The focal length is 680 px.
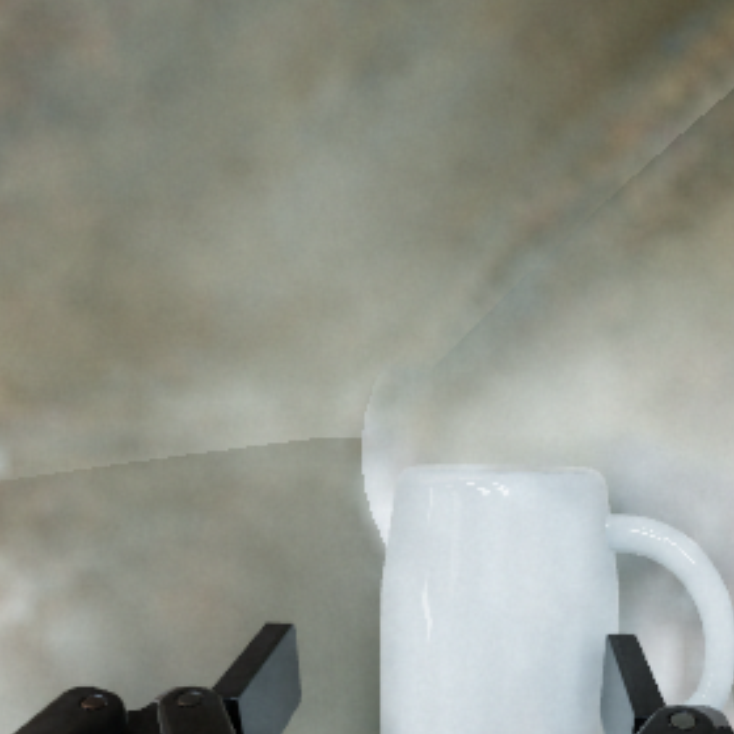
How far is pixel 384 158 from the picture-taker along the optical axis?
149 millimetres

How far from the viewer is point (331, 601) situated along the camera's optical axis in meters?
0.203

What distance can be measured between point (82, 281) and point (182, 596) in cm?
9.2

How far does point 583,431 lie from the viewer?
0.619 feet

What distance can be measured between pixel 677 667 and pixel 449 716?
0.077 m

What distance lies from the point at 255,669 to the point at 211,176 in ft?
0.326

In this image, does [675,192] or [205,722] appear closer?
[205,722]

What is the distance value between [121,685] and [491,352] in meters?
0.144

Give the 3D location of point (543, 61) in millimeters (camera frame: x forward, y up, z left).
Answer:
(140, 71, -38)

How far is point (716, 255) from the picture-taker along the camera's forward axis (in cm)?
16.0

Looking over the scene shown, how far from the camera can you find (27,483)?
15.8 centimetres

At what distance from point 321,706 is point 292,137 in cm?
15.1

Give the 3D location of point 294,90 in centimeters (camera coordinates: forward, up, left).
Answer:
(12.2, 5.3, 1.4)

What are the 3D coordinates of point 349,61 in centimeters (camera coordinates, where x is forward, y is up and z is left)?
(12.1, 5.9, 0.4)

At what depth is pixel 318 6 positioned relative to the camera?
10.7 cm

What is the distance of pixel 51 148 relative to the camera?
10.6 cm

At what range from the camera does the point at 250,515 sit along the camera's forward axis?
0.666 feet

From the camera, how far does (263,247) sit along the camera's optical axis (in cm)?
15.6

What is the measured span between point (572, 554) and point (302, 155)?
10.6cm
